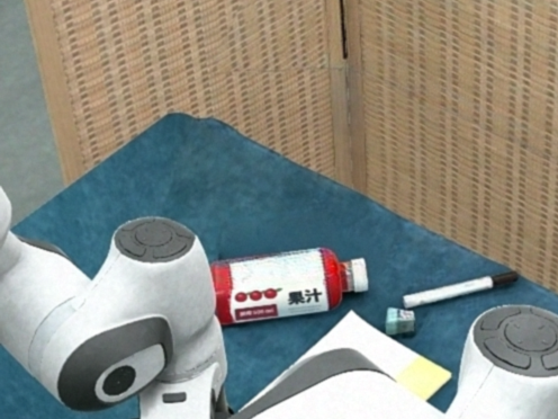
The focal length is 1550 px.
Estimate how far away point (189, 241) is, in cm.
134.8
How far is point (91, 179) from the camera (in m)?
2.041
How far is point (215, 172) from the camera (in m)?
2.038
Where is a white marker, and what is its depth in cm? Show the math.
Pixel: (450, 291)
Edges: (403, 302), (491, 281)
Size in pixels = √((491 − 403)² + (302 − 281)²) = 90 px
Physical size ≈ 10.9 cm
Distance from the camera = focal length × physical size / size in pixels = 1550 × 10.9 / 90 = 187.7 cm
